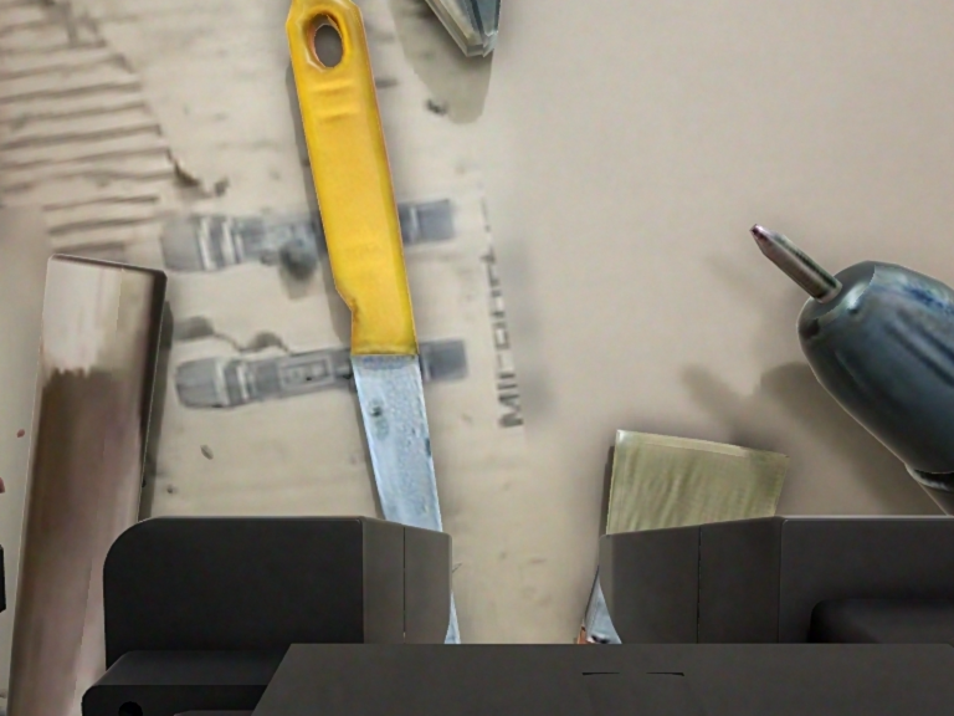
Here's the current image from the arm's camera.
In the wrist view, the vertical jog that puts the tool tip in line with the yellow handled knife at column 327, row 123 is 4.3 inches up.
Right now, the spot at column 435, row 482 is 3.1 inches from the gripper tips.
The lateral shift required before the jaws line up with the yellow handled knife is 2.2 inches to the left.
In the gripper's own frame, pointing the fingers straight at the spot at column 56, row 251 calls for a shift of 5.8 inches to the left and 2.8 inches up.
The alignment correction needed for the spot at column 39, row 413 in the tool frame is 5.6 inches to the left and 0.9 inches up.
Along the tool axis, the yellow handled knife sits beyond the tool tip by 2.5 inches.
